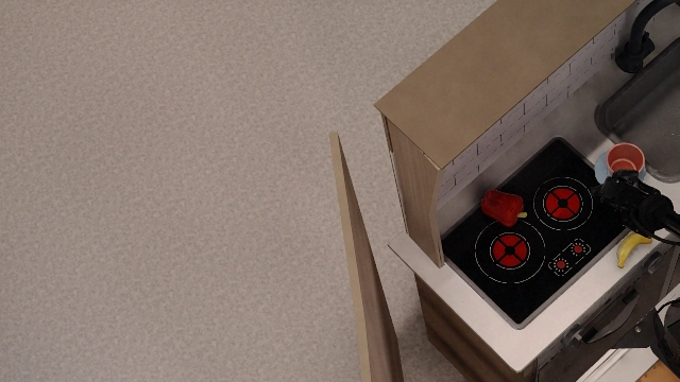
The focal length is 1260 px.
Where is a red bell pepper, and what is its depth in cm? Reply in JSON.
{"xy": [498, 205], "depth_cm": 193.5}
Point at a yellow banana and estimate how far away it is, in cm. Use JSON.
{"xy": [623, 249], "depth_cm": 190.6}
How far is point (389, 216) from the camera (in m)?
2.609
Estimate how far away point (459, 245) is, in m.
1.959
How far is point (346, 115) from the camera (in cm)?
271.9
